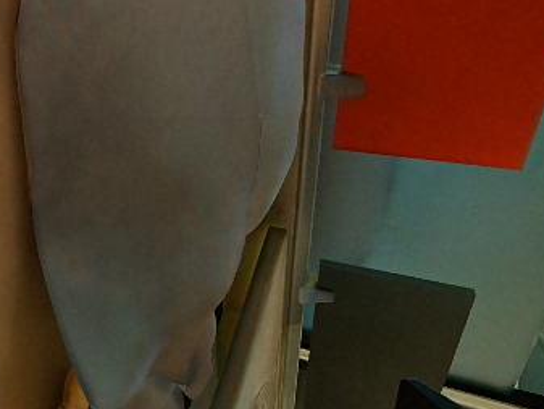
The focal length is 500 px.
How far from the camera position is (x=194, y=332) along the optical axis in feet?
0.826

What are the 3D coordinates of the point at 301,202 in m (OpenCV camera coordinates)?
(0.046, -0.008, 1.055)

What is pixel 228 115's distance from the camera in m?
0.218

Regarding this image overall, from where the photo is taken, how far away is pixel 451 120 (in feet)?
3.064

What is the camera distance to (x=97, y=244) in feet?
0.626

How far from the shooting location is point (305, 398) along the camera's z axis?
1.501 m

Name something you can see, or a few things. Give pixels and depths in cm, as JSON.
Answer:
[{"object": "crumpled cloth", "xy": [123, 122], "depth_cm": 18.9}]

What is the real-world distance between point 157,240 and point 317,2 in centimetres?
69.7

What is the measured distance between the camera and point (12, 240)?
6.68 inches

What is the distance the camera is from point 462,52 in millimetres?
860

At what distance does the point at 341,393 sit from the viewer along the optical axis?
145.0 centimetres

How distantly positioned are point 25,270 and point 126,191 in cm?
5.0

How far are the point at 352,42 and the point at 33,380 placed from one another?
31.22 inches

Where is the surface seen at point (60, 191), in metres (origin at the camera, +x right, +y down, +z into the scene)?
(-0.081, -0.005, 0.178)
